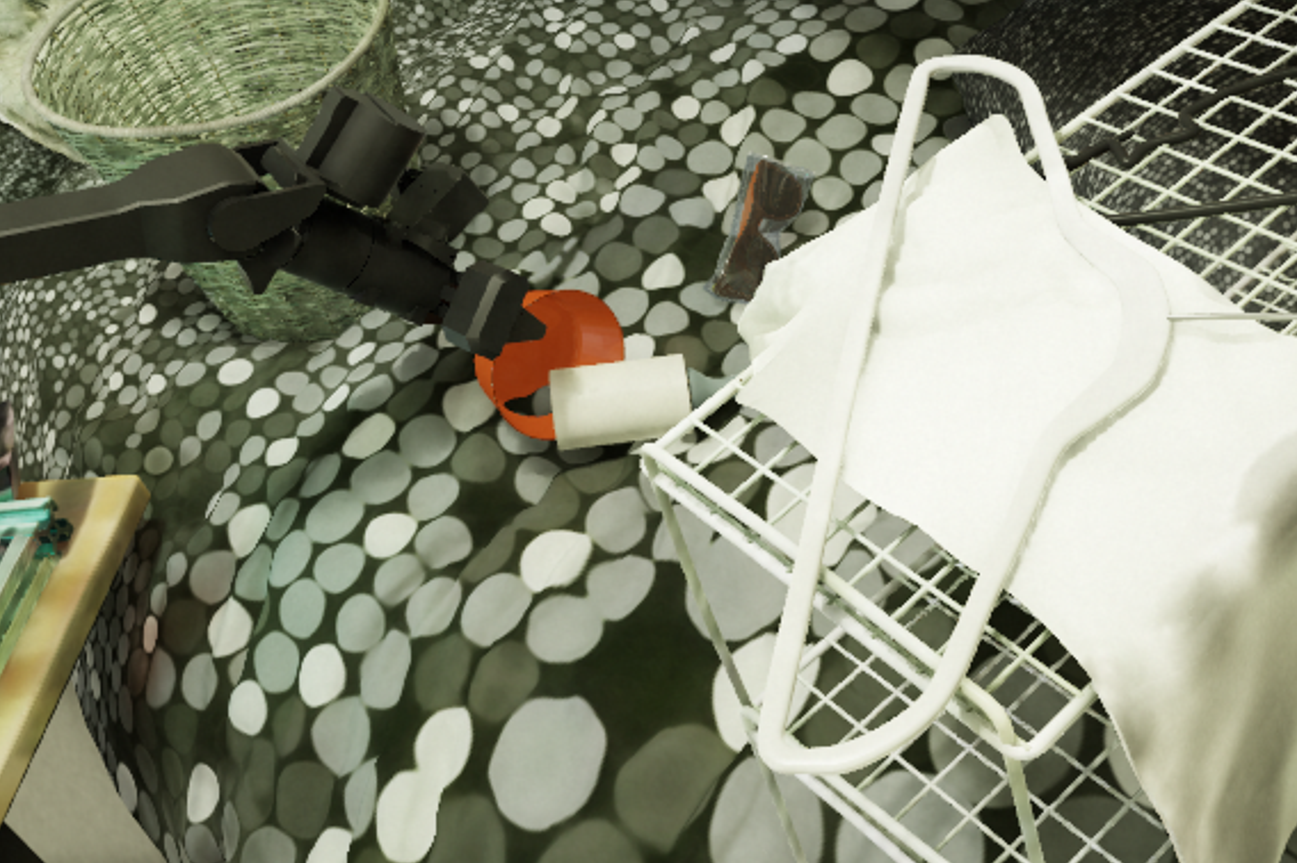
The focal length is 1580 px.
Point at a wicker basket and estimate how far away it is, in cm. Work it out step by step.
Position in the image: (352, 71)
Edge pixels: (21, 84), (392, 14)
Apparent span = √((392 - 21)² + (84 - 14)²) = 378 px
Physical span ≈ 29.0 cm
Depth = focal length · physical span / apparent span = 1580 · 29.0 / 378 = 121.2 cm
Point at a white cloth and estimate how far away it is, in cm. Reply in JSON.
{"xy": [1215, 519], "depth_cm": 58.7}
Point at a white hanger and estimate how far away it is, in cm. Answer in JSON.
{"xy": [1136, 341], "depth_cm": 65.9}
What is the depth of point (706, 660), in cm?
103.6
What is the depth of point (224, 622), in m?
1.186
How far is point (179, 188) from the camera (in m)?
0.972
